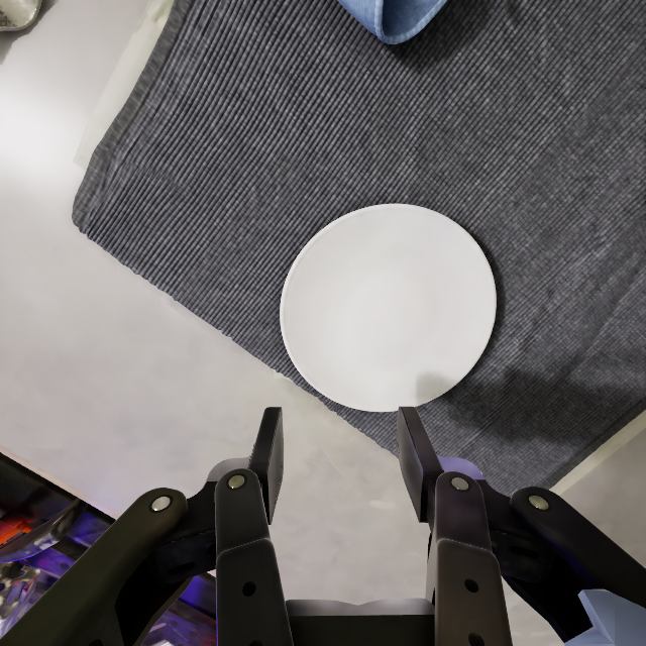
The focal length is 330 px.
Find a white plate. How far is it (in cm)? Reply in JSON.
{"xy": [412, 267], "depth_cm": 21.1}
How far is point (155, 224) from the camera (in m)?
0.208
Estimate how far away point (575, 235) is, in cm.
21.0
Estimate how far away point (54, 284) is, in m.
0.222
